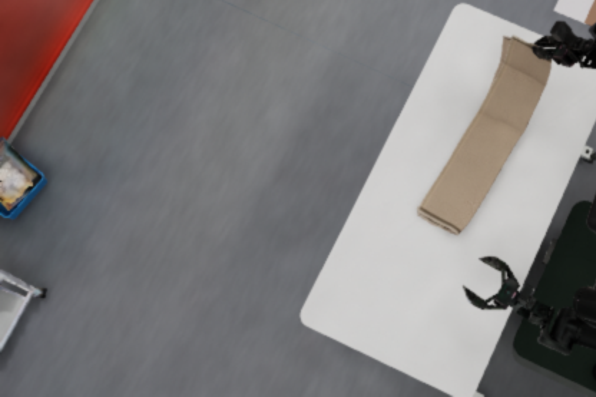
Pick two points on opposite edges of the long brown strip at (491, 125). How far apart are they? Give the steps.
Real span ≈ 65.9 cm
Edge pixels: (441, 227), (533, 44)
Apparent span = sqrt((533 - 441)^2 + (227 - 44)^2) = 205 px
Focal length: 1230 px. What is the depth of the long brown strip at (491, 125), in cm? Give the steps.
Depth = focal length * real span / apparent span = 1230 * 65.9 / 205 = 395.4 cm
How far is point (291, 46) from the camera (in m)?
5.020
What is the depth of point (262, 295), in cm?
465.6
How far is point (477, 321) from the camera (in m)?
3.822
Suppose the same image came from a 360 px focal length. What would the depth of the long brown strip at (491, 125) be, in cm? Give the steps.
Depth = focal length * real span / apparent span = 360 * 65.9 / 205 = 115.7 cm
